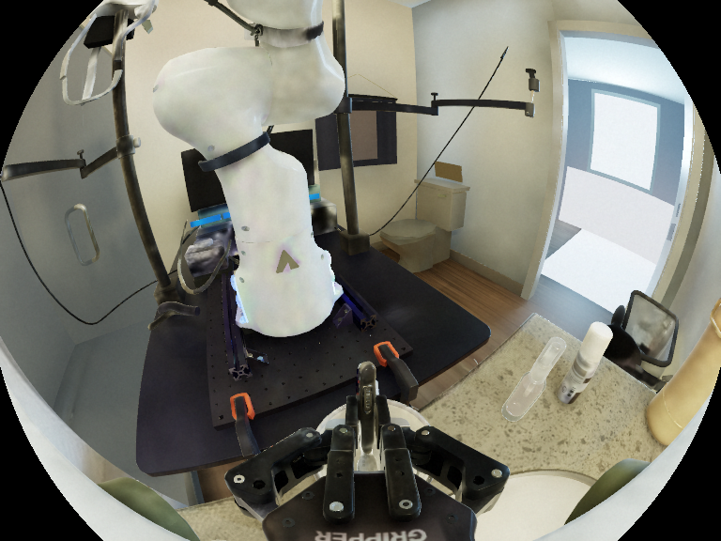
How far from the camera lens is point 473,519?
0.192ft

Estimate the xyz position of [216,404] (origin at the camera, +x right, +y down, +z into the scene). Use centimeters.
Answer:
(-19.7, 18.3, 28.0)

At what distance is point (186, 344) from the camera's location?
0.393 metres

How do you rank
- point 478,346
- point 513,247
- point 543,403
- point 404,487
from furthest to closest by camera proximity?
point 513,247 → point 478,346 → point 543,403 → point 404,487

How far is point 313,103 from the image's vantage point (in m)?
0.267

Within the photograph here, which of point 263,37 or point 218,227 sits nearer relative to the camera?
point 263,37

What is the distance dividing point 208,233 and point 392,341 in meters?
0.578

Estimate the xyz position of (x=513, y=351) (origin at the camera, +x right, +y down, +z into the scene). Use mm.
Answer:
(244, 129, 345)

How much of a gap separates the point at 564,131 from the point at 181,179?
100.99 inches

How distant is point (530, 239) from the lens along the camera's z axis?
158.5 cm

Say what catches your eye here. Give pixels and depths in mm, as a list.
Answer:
- off-white cable [192, 292]: 381 mm
- small cylindrical container [575, 379]: 225 mm

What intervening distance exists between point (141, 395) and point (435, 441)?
1.474 ft

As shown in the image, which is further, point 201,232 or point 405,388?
point 201,232

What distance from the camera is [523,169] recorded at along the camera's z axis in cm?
146.0

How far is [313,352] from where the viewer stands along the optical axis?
1.210 ft

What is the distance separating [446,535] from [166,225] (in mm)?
2019

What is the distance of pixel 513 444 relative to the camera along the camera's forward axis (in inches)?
8.50

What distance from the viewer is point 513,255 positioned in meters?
1.756
